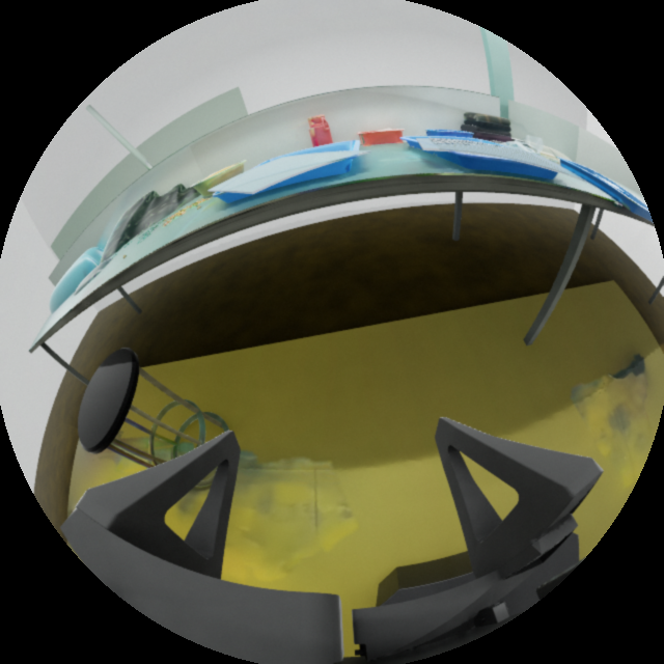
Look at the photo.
the clear grooved sorting plate at [437, 144] / the stool at [119, 386] distance ... 0.98 m
the red plastic crate at [365, 137] distance from viewpoint ... 0.57 m
the point at [298, 322]/the clear frosted plate at [267, 184] closer to camera ... the clear frosted plate at [267, 184]
the point at [324, 325] depth (from camera) ... 1.23 m
the red plastic crate at [365, 137] ↔ the clear frosted plate at [267, 184] distance ... 0.56 m
the clear grooved sorting plate at [437, 144] distance from viewpoint ... 0.31 m
